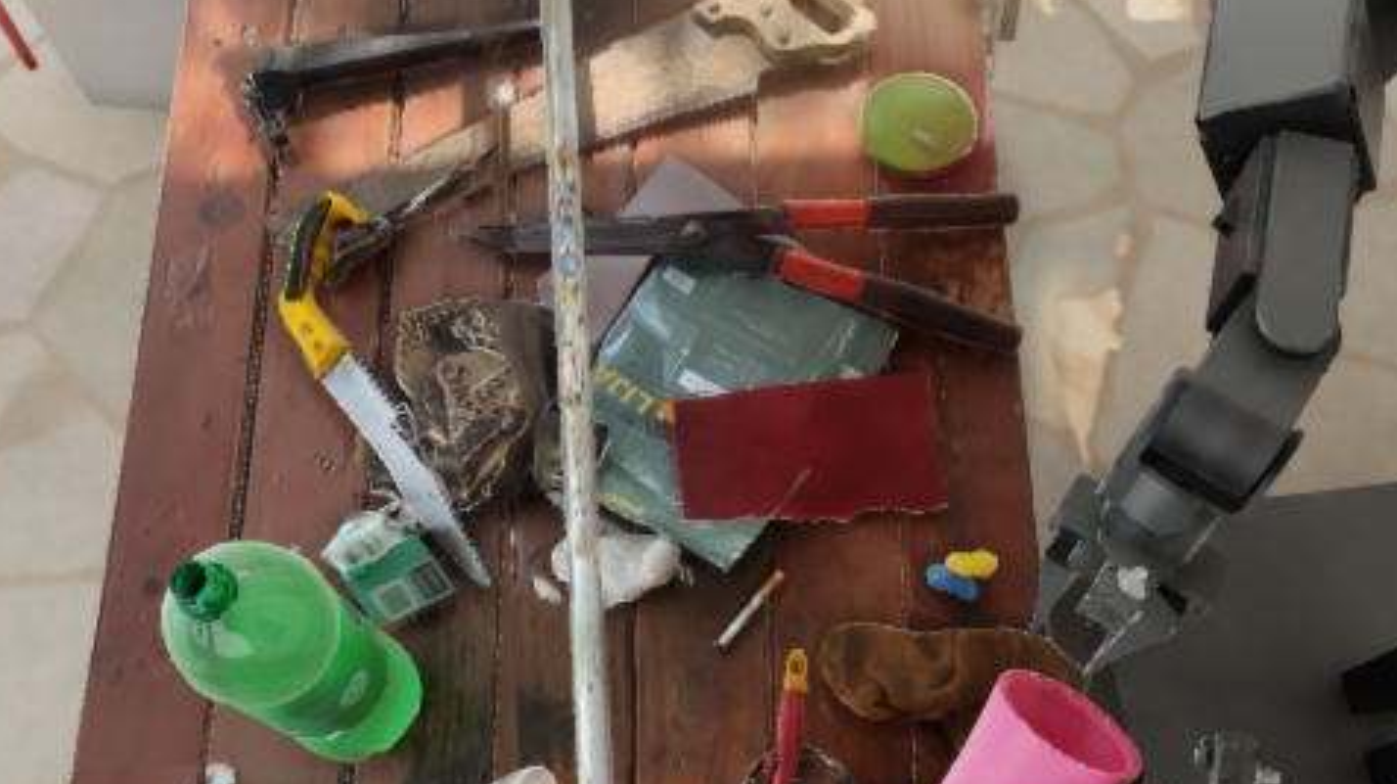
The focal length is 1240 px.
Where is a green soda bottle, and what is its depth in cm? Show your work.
Position in the image: (283, 656)
Edge pixels: (239, 710), (343, 598)
Size in pixels = √((343 − 239)² + (710 − 598)²) = 153 px
Actual size ≈ 9.1 cm
Distance = focal length × actual size / size in pixels = 1240 × 9.1 / 153 = 73.8 cm
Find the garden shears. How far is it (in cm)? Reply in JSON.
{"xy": [752, 256], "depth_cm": 106.1}
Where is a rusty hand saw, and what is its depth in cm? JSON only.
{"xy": [685, 60], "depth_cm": 114.7}
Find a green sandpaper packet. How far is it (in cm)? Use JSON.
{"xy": [779, 324], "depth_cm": 106.3}
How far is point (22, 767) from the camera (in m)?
1.754
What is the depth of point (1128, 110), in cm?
208.0
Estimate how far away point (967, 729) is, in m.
0.935
